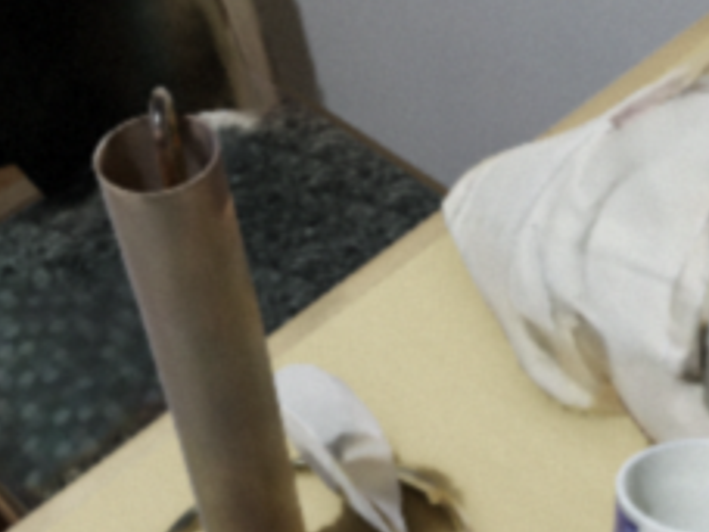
line length the white curved sheet at pixel (318, 409) to the surface at (296, 415):
1.2 cm.
camera-to-white curved sheet at pixel (318, 409) distance:
83.8 cm.
camera depth of the brown tube at pixel (178, 287):
63.5 cm.
distance to the surface at (651, 163) minus distance to the surface at (651, 483):
13.1 cm.
dist the surface at (234, 60) to the brown tube at pixel (178, 287):
96.9 cm.
the surface at (617, 210) range from camera:
81.6 cm.
the surface at (489, 191) distance to camera:
94.5 cm.
